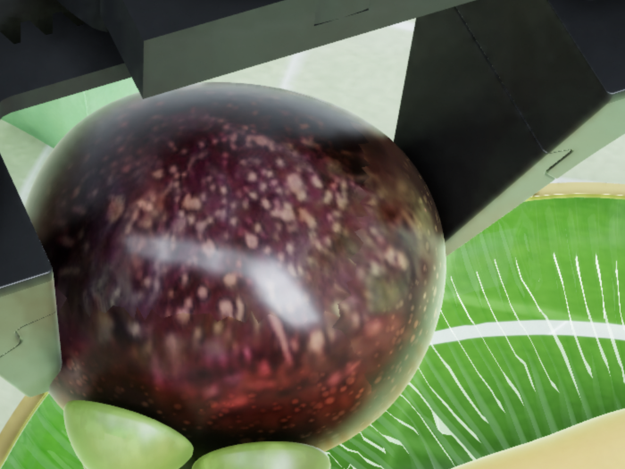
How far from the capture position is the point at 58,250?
12.74 inches

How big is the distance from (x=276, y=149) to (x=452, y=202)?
0.109ft

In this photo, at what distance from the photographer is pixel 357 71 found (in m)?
0.53

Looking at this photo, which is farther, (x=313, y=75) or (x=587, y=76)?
(x=313, y=75)

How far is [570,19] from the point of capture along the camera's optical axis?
11.82 inches

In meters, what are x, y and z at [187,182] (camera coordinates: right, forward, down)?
(-0.017, 0.316, -0.007)

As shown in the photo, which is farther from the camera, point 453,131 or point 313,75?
point 313,75

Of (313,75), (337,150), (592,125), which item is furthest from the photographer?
(313,75)

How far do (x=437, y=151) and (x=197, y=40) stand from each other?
0.10 m

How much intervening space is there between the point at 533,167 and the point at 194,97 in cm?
5.0

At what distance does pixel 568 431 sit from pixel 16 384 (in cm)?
13.3

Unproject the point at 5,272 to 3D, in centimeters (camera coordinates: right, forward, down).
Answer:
(-3.6, 27.1, 0.5)

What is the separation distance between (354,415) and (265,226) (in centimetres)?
3.4

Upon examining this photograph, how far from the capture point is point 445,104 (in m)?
0.34

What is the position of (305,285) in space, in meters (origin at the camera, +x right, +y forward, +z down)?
(-0.001, 0.317, 0.007)

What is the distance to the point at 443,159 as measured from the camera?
0.34 meters

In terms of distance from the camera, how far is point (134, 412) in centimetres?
31.8

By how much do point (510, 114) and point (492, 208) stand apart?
21 mm

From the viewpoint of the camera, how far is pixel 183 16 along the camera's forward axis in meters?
0.25

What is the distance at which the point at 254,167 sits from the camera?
317 millimetres

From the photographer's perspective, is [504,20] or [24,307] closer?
[24,307]

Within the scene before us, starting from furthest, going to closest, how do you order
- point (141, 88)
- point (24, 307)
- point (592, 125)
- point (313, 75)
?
point (313, 75)
point (592, 125)
point (24, 307)
point (141, 88)

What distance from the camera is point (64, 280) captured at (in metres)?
0.32
